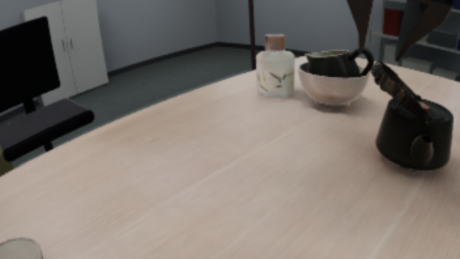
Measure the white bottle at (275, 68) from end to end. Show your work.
True size ≈ 7.8 cm
Edges: (275, 52), (275, 98)
Apparent size = 98 − 52 = 46 px
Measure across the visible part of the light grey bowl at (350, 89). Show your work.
True size ≈ 9.7 cm
Edges: (300, 82), (362, 92)
Apparent size = √((362 − 300)² + (92 − 82)²) = 63 px
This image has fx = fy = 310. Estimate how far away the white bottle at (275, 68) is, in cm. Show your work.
Depth = focal length × true size ÷ apparent size = 310 × 7.8 ÷ 46 = 52.6 cm
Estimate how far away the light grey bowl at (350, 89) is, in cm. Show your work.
Depth = focal length × true size ÷ apparent size = 310 × 9.7 ÷ 63 = 47.7 cm
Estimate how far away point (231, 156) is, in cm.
36.2
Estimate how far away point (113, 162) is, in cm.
35.6
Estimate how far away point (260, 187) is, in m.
0.310
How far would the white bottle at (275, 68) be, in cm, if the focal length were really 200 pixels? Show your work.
Depth = focal length × true size ÷ apparent size = 200 × 7.8 ÷ 46 = 33.9 cm
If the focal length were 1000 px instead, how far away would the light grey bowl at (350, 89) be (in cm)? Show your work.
Depth = focal length × true size ÷ apparent size = 1000 × 9.7 ÷ 63 = 154.0 cm
